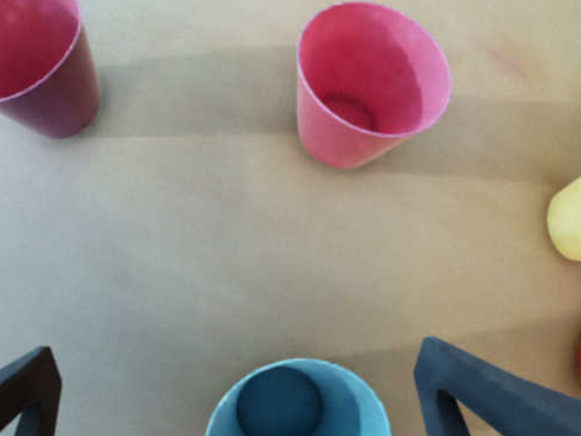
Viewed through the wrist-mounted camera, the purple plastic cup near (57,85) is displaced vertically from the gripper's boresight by 6 cm up.
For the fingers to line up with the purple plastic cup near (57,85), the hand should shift 9 cm left.
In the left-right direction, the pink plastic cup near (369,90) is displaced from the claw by 9 cm right.
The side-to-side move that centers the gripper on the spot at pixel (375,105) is 9 cm right.
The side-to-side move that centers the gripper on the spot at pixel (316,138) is 4 cm right.
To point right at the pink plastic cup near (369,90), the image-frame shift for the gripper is up.
